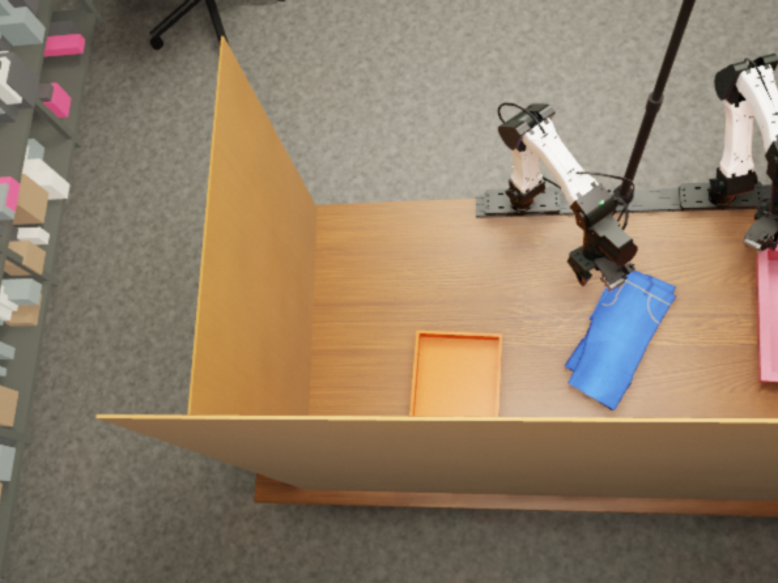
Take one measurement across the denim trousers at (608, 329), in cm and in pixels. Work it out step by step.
True size ≈ 15.4 cm
Edges: (589, 319), (645, 349)
Apparent size = √((645 - 589)² + (349 - 319)²) = 64 px
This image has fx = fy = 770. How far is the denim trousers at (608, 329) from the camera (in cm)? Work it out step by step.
Depth = focal length × true size / apparent size = 770 × 15.4 / 64 = 185.3 cm
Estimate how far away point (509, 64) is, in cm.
310.9
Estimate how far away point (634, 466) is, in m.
1.248
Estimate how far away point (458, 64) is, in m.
3.151
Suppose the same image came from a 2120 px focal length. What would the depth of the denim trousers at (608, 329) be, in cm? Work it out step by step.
Depth = focal length × true size / apparent size = 2120 × 15.4 / 64 = 510.1 cm
